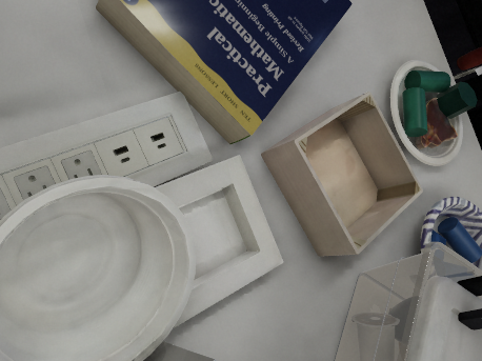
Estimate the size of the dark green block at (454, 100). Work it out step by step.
Real size ≈ 5.3 cm
Edges: (439, 108), (474, 91)
Apparent size = √((474 - 439)² + (108 - 91)²) = 39 px
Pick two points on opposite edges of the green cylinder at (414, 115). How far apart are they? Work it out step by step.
Real size ≈ 6.6 cm
Edges: (413, 87), (416, 136)
Apparent size = √((416 - 413)² + (136 - 87)²) = 49 px
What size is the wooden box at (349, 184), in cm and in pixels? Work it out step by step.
Real size ≈ 13.8 cm
Edges: (313, 120), (378, 234)
Apparent size = √((378 - 313)² + (234 - 120)²) = 131 px
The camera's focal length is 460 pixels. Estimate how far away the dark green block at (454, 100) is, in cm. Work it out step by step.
Distance from the camera = focal length · real size / apparent size = 460 · 5.3 / 39 = 62.5 cm
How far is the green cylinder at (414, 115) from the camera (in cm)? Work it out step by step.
Distance from the camera = focal length · real size / apparent size = 460 · 6.6 / 49 = 62.0 cm
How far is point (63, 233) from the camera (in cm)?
34.0
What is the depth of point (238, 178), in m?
0.442
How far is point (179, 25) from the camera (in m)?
0.424
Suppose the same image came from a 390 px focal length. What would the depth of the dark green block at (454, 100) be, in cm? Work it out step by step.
Distance from the camera = focal length · real size / apparent size = 390 · 5.3 / 39 = 53.0 cm
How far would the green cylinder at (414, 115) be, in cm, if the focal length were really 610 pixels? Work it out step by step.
Distance from the camera = focal length · real size / apparent size = 610 · 6.6 / 49 = 82.2 cm
